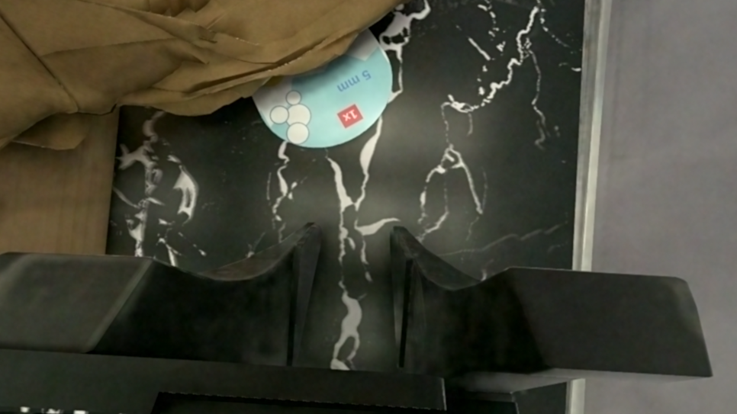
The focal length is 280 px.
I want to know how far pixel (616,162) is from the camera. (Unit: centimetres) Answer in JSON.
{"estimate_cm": 15.8}
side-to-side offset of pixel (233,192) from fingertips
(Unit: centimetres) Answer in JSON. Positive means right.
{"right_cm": -7.3}
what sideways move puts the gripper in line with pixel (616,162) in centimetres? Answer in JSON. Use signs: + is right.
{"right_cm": 14.3}
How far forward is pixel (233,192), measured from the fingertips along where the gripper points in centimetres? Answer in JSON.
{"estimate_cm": 2.0}
